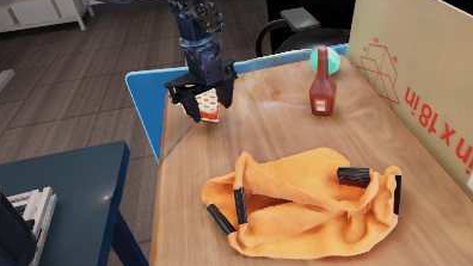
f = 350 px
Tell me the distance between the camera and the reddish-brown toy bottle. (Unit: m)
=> Around 0.491 m.
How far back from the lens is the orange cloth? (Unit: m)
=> Somewhere near 0.348 m.
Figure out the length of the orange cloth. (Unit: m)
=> Roughly 0.204 m.
